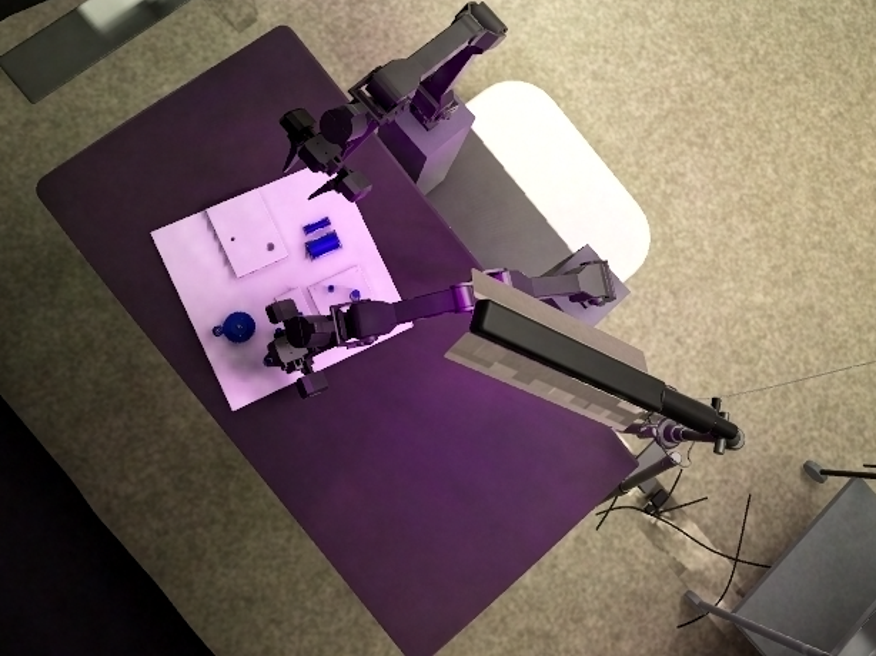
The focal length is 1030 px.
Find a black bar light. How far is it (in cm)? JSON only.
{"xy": [528, 317], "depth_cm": 147.3}
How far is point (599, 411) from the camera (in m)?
1.562
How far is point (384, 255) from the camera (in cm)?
209.7
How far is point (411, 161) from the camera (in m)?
2.277
